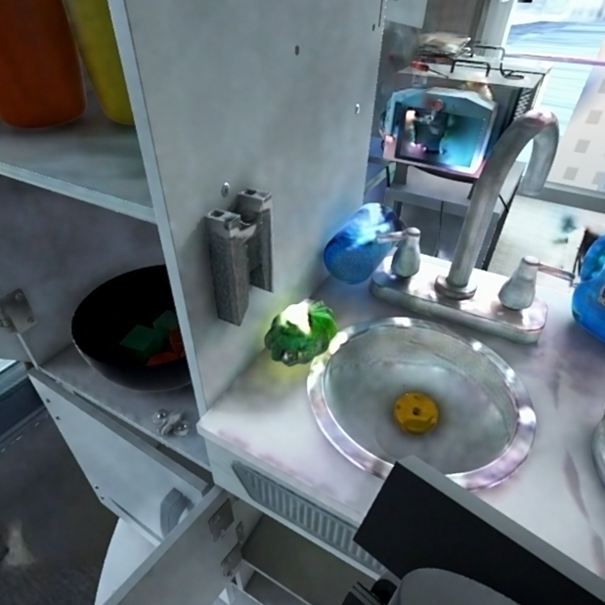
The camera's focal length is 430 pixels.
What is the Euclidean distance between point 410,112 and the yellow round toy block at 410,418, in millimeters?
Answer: My estimate is 1389 millimetres.
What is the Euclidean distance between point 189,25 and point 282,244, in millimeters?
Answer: My estimate is 168 millimetres.
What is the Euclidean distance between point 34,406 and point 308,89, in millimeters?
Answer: My estimate is 1916 millimetres.
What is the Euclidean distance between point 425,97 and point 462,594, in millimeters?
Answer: My estimate is 1607 millimetres.
